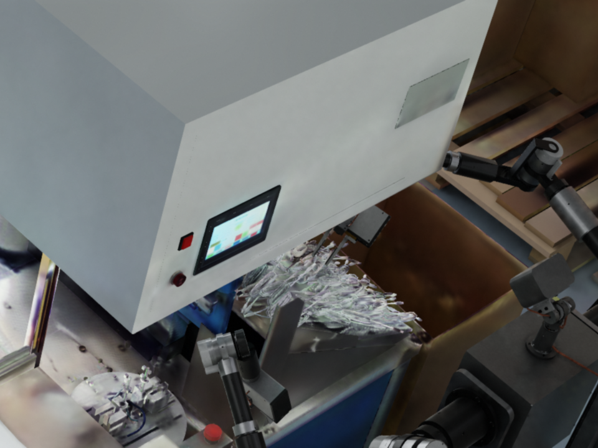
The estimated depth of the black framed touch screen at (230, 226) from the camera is 3.3 meters.
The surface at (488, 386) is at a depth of 3.7 meters.
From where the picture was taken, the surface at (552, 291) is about 3.6 meters away.
